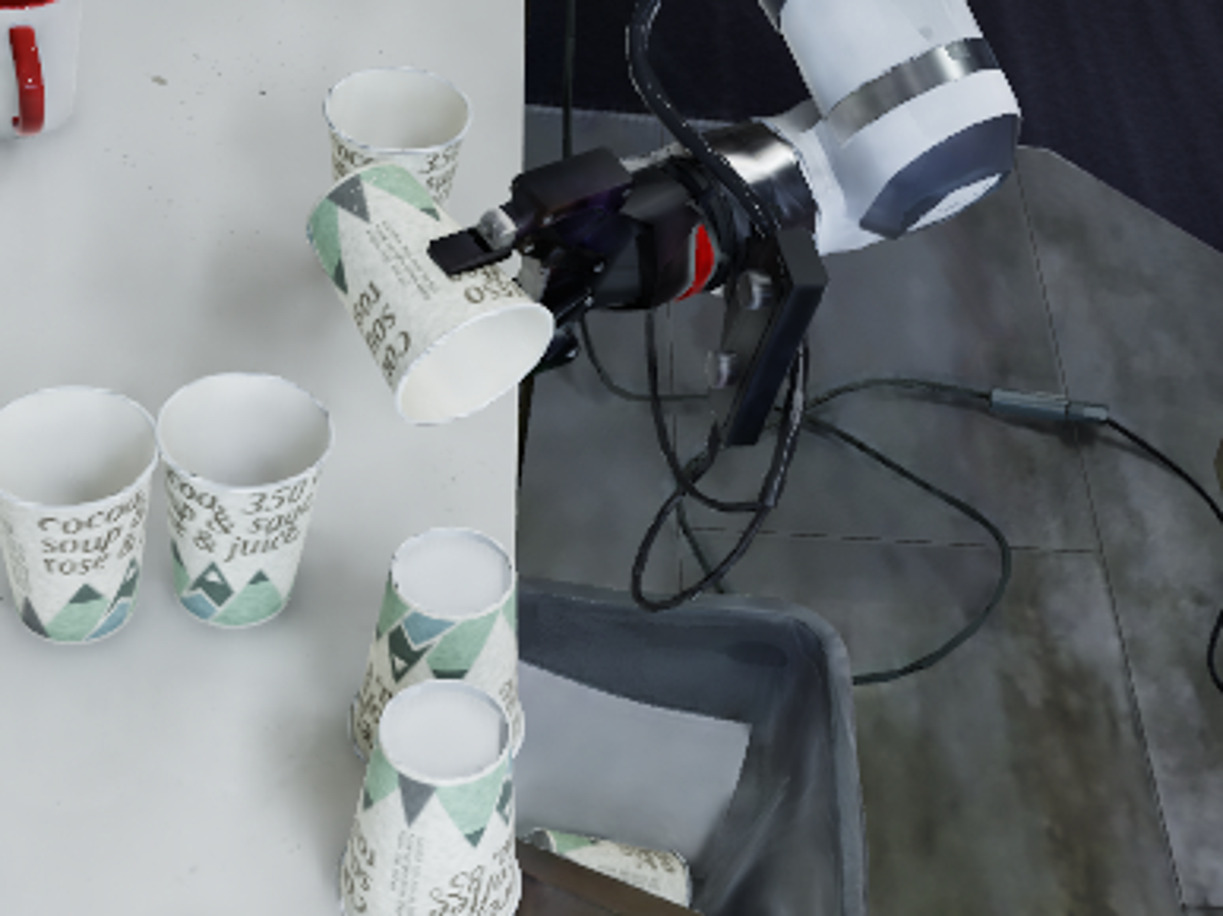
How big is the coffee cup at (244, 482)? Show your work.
Physical span ≈ 13.5 cm
Edges: (244, 373), (244, 627)
Span in the image = 627 − 373 = 254 px
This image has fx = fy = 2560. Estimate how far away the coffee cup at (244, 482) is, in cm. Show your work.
Depth = focal length × physical span / span in the image = 2560 × 13.5 / 254 = 136.1 cm
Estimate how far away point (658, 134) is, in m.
3.245
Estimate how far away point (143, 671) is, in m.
1.318
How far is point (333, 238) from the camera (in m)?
1.265
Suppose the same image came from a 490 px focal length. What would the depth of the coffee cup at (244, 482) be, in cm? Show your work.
Depth = focal length × physical span / span in the image = 490 × 13.5 / 254 = 26.0 cm
